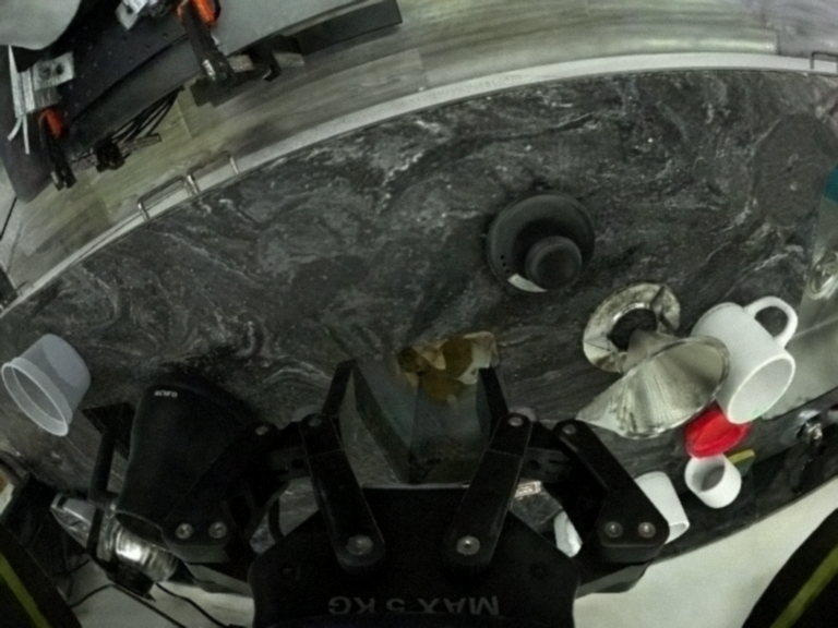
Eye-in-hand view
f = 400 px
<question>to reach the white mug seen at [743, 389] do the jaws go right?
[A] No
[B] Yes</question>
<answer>B</answer>
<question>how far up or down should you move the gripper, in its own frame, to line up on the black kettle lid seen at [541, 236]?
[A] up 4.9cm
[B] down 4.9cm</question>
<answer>A</answer>
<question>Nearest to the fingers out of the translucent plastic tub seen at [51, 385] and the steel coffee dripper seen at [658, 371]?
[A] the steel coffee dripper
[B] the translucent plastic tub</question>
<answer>A</answer>
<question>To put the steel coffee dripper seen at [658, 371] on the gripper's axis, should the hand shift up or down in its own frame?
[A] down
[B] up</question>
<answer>A</answer>
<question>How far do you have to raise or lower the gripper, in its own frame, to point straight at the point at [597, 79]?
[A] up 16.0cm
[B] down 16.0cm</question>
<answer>A</answer>
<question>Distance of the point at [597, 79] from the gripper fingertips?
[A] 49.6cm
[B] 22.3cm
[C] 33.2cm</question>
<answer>B</answer>
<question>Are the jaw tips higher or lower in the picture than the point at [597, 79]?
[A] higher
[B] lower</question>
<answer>B</answer>
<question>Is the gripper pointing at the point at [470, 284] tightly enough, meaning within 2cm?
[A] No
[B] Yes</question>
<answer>A</answer>
